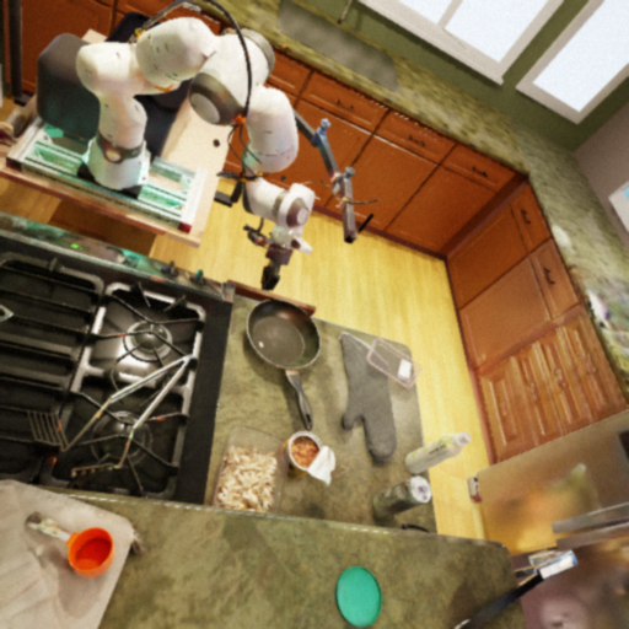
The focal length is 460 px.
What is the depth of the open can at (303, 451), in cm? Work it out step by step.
Actual size ≈ 5.9 cm
Edges: (292, 443), (314, 459)
Size in the image = √((314 - 292)² + (459 - 443)²) = 27 px
Depth = focal length · actual size / size in the image = 460 · 5.9 / 27 = 100.5 cm
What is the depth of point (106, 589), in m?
0.61
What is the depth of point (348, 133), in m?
2.54
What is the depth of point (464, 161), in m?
2.67
